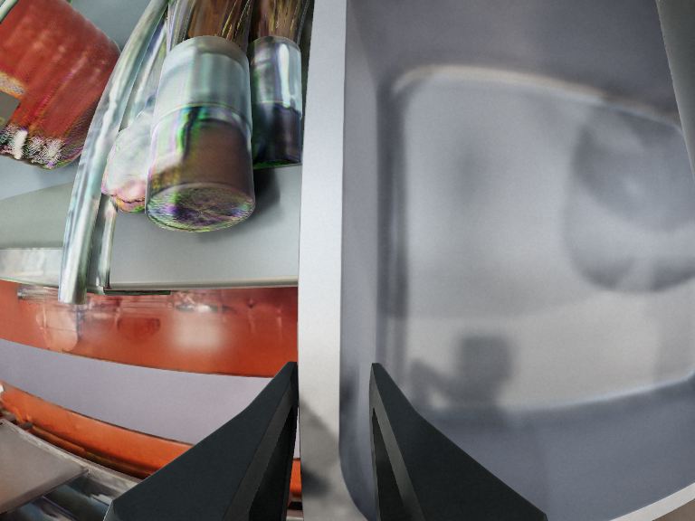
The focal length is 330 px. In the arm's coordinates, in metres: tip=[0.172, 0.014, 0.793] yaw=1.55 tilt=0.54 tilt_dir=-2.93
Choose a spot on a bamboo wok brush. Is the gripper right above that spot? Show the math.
Bamboo wok brush: pixel (198, 146)
Spot straight below the gripper: (380, 297)
Offset right in the picture ≈ -0.074 m
Offset up in the picture ≈ 0.095 m
Picture right, in the arm's axes = (cos(yaw), sin(yaw)) = (cos(1.55), sin(1.55)) = (0.021, 1.000)
Picture up, in the arm's axes = (-sin(yaw), cos(yaw)) = (-1.000, 0.021)
Move = offset right × picture right + offset up × picture up = -0.074 × (0.021, 1.000) + 0.095 × (-1.000, 0.021) = (-0.097, -0.072) m
New position = tip + move = (0.172, 0.014) + (-0.097, -0.072) = (0.075, -0.058) m
Length of the move = √((-0.097)² + (-0.072)²) = 0.121 m
Lined up (within 0.02 m)? 0.121 ≥ 0.02, so no
